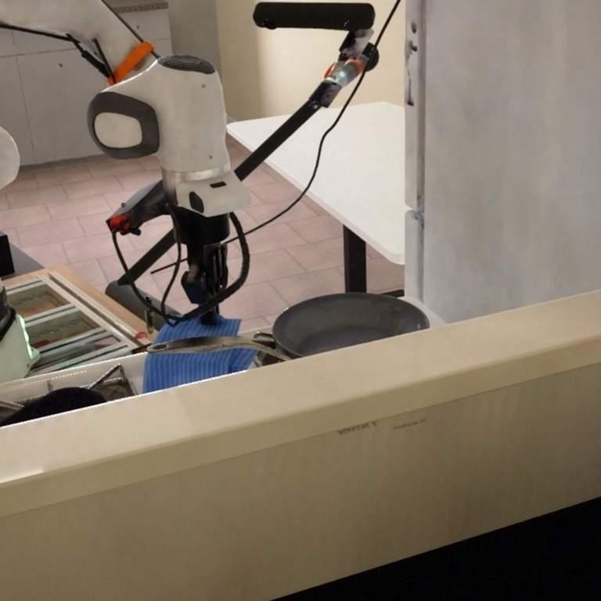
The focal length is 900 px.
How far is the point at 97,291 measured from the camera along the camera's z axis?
1.808m

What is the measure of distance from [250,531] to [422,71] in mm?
857

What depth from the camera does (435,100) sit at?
1.308 meters

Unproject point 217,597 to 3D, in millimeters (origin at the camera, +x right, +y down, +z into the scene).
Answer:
(-65, 233, 708)

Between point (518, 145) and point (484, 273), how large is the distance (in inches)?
8.33

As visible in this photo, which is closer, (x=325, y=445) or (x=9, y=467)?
(x=9, y=467)

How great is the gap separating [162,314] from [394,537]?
17.97 inches

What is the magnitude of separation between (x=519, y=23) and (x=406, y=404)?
0.598m

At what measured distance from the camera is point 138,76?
111.6 centimetres

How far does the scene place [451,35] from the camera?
123.2 cm

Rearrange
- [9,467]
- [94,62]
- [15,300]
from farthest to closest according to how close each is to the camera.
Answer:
[15,300], [94,62], [9,467]

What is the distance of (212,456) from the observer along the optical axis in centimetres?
63.8

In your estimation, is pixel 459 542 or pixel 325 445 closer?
pixel 325 445

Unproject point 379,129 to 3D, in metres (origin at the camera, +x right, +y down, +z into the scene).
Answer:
(0.259, -0.562, 2.967)

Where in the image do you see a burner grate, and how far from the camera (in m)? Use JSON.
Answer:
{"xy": [104, 377], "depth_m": 1.196}

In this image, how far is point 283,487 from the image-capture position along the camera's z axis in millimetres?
689

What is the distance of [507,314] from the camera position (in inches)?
30.49

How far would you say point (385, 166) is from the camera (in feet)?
8.535
